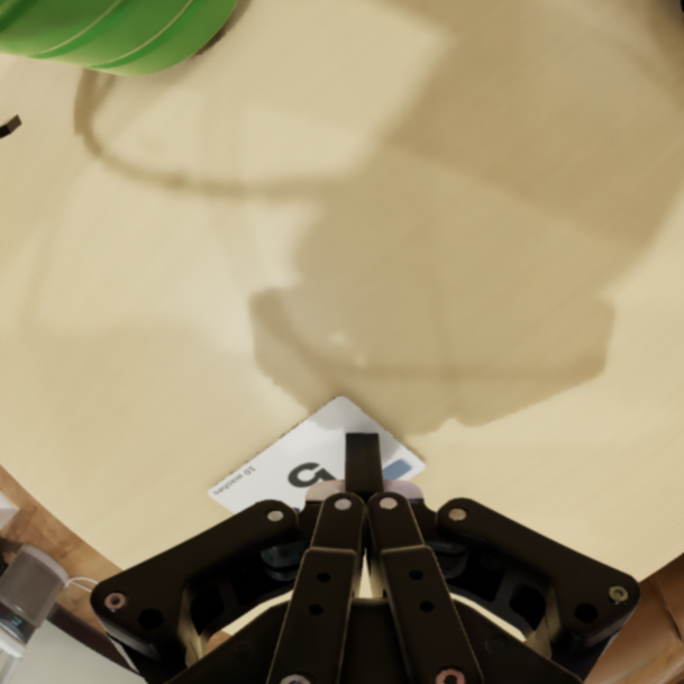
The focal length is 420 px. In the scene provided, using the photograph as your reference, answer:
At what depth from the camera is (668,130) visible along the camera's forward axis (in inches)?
3.82

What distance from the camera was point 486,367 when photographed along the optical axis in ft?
0.458

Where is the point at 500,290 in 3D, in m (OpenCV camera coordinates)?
(0.051, -0.016, 0.127)

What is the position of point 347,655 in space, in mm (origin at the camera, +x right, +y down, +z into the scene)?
(1, 61, 66)

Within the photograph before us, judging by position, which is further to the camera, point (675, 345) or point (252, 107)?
point (675, 345)

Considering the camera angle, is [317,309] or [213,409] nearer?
[317,309]

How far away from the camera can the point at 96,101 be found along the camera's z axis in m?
0.108

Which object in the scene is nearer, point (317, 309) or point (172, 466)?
point (317, 309)

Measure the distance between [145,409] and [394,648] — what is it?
0.440ft

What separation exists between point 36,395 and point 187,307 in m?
0.107

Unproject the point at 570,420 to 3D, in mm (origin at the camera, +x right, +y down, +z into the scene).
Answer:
(91, 33, 148)

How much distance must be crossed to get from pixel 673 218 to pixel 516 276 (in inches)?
2.63

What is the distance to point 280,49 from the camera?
0.100 meters

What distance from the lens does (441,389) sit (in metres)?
0.144

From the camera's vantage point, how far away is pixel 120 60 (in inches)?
3.08

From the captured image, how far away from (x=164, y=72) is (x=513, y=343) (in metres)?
0.147

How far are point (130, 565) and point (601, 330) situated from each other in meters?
0.288

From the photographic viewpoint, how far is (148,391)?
155 mm

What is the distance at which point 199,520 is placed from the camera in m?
0.188

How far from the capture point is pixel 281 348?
0.142 meters

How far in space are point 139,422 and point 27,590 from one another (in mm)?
1464
